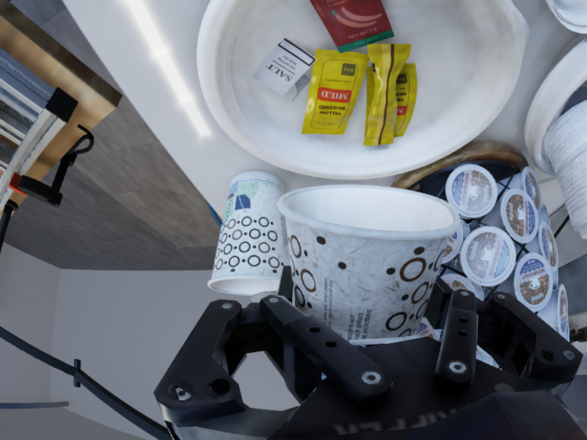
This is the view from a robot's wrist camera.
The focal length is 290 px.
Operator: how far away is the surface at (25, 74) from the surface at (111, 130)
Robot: 136.4 centimetres
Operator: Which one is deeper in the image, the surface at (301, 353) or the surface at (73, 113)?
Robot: the surface at (73, 113)
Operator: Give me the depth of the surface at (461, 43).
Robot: 14.3 centimetres
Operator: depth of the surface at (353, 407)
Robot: 6.2 centimetres
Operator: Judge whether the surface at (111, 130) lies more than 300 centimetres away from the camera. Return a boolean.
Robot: false
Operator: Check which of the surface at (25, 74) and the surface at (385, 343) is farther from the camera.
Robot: the surface at (25, 74)
